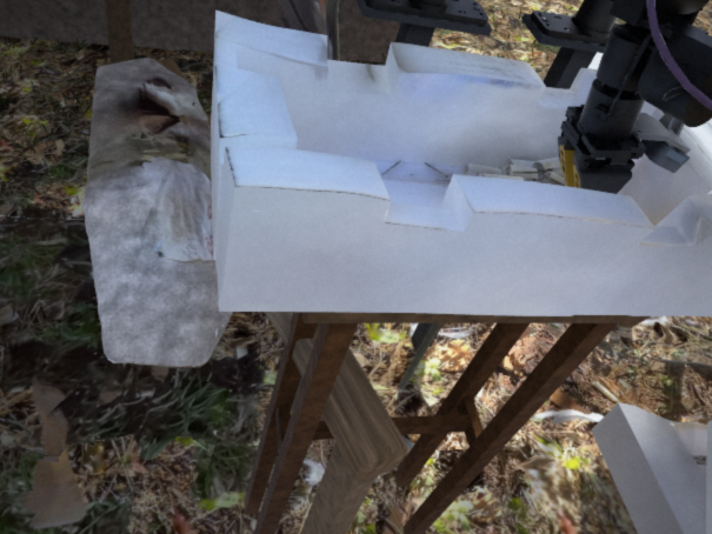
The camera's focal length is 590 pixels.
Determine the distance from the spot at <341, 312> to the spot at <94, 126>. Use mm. My estimate is 731 millimeters.
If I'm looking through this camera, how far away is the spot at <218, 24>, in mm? About 638 millimeters.
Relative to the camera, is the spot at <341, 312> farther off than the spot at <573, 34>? No
